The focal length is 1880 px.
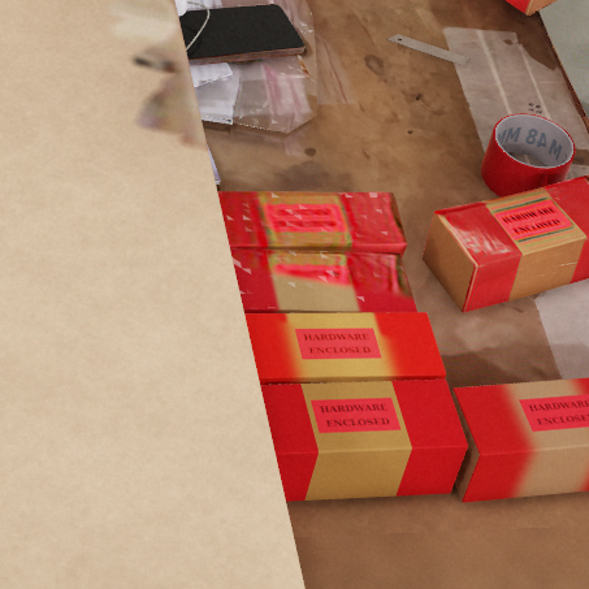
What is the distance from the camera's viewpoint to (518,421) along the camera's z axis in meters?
1.67

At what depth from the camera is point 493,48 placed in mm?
2177

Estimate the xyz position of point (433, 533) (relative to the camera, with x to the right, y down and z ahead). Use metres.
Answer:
(0.122, 0.209, 1.654)

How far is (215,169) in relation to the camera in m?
1.92

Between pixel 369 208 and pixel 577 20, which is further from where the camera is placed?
pixel 577 20

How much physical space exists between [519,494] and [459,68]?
0.62m

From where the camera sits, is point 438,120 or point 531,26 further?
point 531,26

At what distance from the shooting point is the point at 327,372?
167.3cm

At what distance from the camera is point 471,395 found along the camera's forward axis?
1.68 metres

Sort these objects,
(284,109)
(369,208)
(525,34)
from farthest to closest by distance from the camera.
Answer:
(525,34) > (284,109) > (369,208)

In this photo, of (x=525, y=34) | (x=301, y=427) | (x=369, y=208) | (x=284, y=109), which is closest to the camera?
(x=301, y=427)

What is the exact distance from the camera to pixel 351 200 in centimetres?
183.7

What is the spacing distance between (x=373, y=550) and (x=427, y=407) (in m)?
0.14

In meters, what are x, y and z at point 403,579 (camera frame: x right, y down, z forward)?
(0.093, 0.243, 1.613)

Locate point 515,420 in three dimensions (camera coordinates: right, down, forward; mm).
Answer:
(196, 112, 1672)

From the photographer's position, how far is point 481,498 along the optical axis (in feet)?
5.53

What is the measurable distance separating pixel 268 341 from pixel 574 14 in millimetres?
2098

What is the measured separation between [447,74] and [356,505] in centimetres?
64.7

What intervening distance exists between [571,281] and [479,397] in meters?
0.28

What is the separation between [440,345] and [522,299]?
4.64 inches

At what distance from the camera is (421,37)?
216.8cm

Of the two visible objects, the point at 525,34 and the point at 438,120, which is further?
the point at 525,34

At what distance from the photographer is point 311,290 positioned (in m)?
1.74
